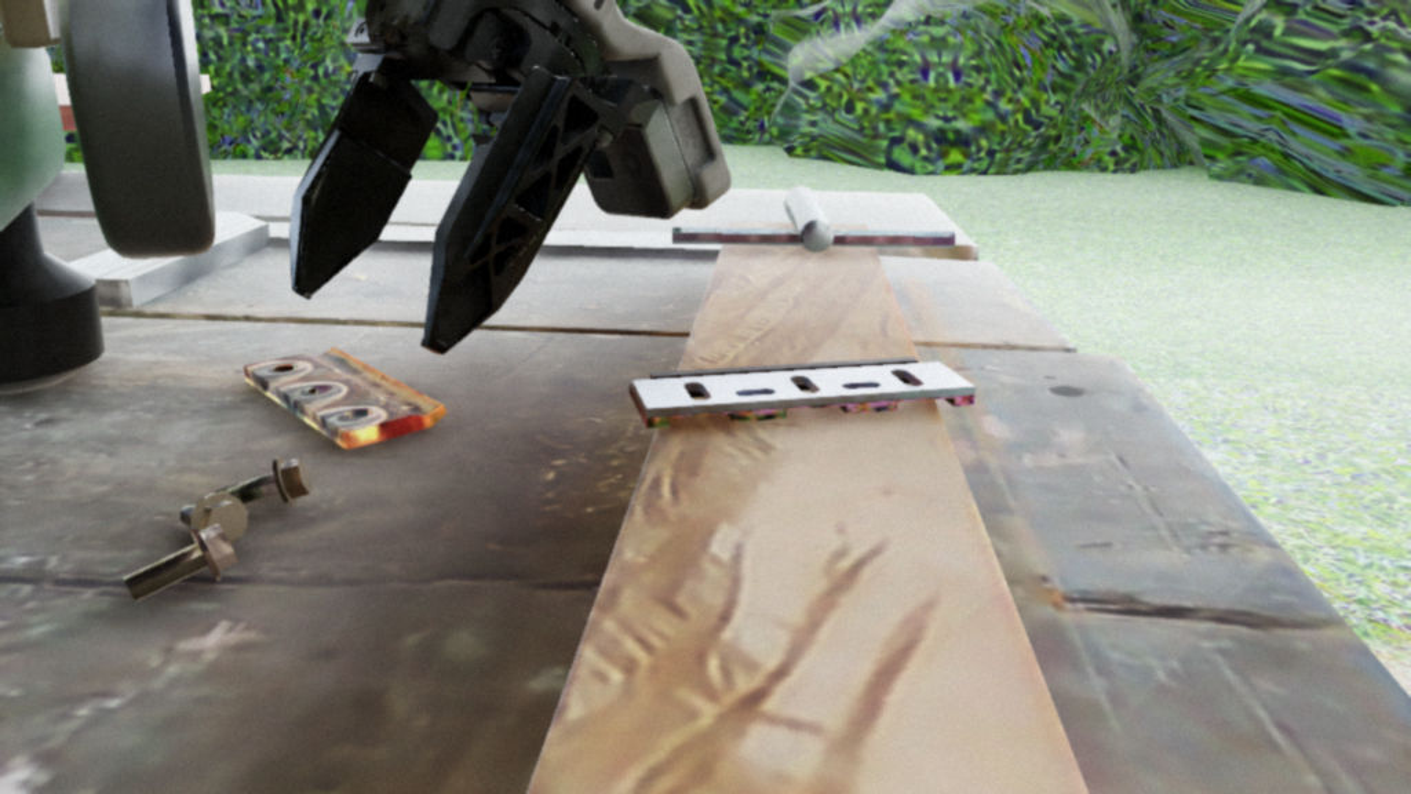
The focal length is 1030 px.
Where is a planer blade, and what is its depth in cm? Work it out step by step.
Position in the image: (827, 385)
Opposite edges: (634, 401), (962, 378)
Apparent size = sqrt((962 - 634)**2 + (401 - 378)**2) = 329 px
Actual size ~ 7.7 cm
Distance = focal length * actual size / apparent size = 1030 * 7.7 / 329 = 24.1 cm
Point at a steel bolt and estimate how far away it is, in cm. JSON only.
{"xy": [206, 556], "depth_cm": 20.0}
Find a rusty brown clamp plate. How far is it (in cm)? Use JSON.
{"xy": [350, 388], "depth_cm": 30.1}
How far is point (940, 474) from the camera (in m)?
0.199
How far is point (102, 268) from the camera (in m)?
0.413
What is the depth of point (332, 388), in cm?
30.1
